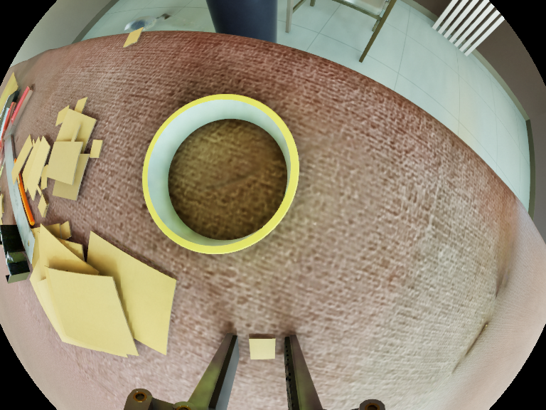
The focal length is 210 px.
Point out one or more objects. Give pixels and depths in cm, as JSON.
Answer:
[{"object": "chair", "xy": [375, 9], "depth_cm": 56.7}, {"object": "yellow cardboard rectangle", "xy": [65, 173], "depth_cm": 11.2}, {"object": "yellow tape roll", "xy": [153, 166], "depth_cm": 10.0}]

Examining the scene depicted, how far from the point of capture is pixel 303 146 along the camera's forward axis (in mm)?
120

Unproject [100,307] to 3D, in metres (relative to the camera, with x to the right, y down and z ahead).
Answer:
(-0.130, 0.077, 0.102)

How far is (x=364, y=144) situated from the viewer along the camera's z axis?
120 mm

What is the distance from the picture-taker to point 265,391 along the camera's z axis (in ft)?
0.364

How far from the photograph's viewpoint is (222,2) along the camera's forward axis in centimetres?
27.9

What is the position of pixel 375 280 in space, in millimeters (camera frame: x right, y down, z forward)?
(66, 49, 116)

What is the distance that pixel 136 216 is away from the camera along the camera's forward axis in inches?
4.66

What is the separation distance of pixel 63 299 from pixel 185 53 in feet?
0.772

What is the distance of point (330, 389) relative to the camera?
0.363 ft

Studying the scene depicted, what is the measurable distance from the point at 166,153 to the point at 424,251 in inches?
7.29

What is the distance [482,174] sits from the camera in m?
0.119

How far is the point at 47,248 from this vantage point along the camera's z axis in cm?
10.4

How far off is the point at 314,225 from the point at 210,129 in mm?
88

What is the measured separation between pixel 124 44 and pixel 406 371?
414 mm
